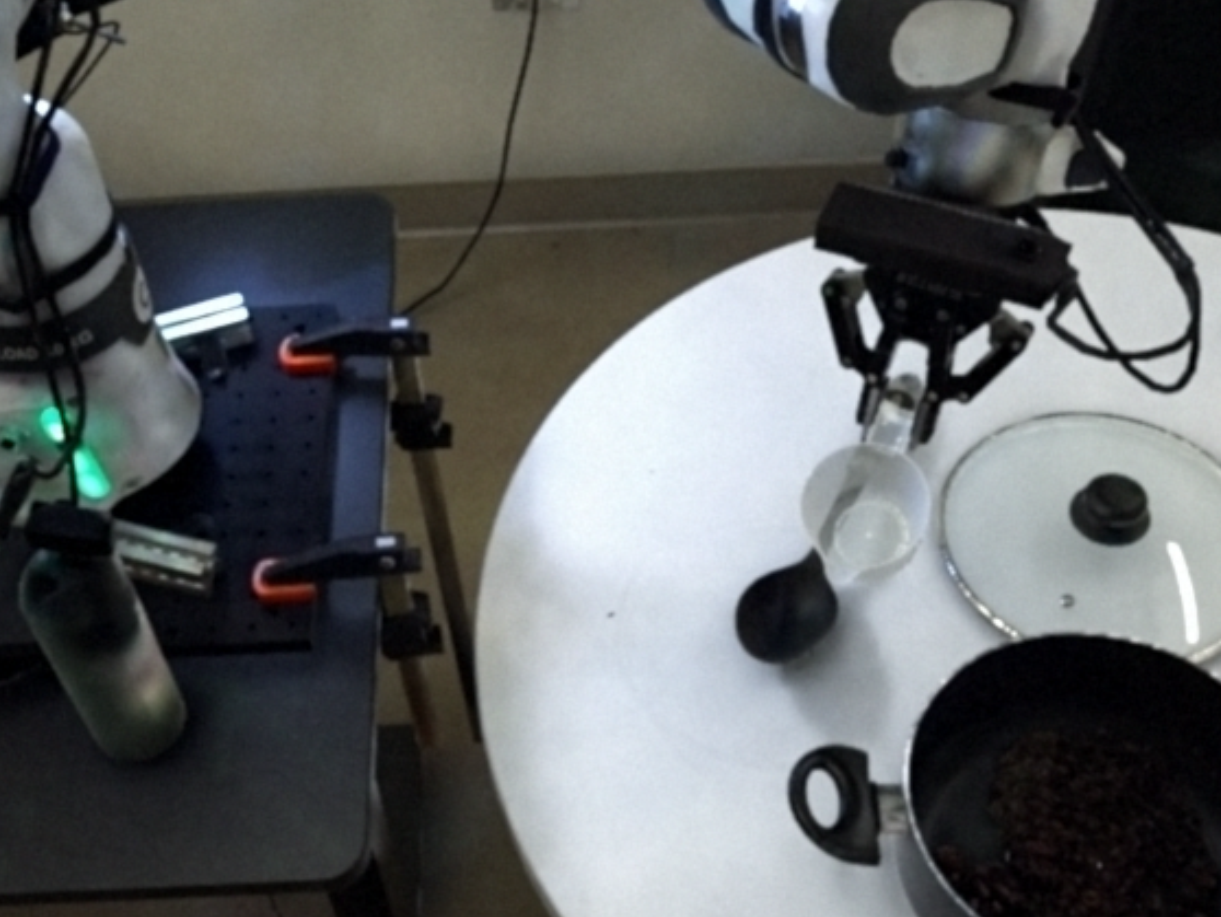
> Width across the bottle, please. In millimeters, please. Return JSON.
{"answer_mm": 56}
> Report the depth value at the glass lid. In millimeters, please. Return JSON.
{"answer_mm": 1157}
